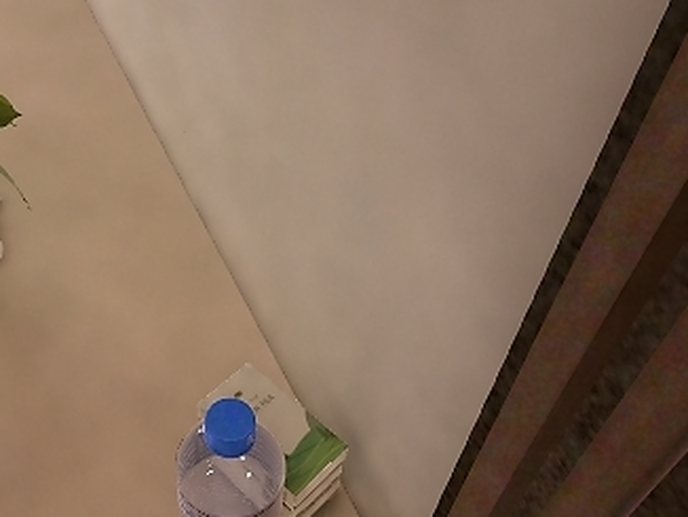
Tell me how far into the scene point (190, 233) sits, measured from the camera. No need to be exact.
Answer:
79 cm
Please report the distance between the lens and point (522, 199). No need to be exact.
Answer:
32 cm
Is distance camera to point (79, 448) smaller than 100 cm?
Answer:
yes
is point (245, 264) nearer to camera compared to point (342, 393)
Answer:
no
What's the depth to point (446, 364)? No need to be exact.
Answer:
42 cm
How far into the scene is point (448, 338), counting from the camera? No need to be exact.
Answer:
41 cm
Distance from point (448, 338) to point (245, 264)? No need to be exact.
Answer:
33 cm
